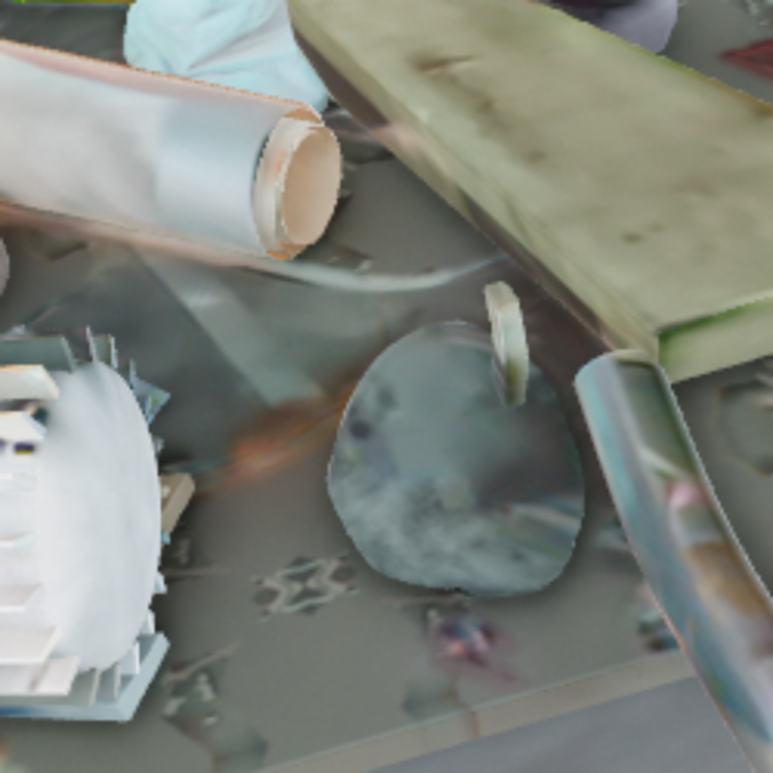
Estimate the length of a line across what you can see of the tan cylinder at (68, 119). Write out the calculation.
True size ≈ 8.8 cm
Opposite edges: (49, 209), (82, 55)
Size in the image = sqrt((82 - 49)^2 + (209 - 55)^2) = 157 px
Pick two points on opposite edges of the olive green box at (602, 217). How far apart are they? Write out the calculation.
True size ≈ 13.0 cm
Opposite edges: (564, 305), (671, 62)
Size in the image = sqrt((671 - 564)^2 + (305 - 62)^2) = 266 px
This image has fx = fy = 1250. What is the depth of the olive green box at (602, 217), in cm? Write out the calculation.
Depth = focal length * true size / size in the image = 1250 * 13.0 / 266 = 61.1 cm
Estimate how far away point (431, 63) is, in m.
0.63
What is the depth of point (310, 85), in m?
0.71
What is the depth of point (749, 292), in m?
0.52
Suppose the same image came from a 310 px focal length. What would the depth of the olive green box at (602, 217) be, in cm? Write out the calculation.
Depth = focal length * true size / size in the image = 310 * 13.0 / 266 = 15.2 cm
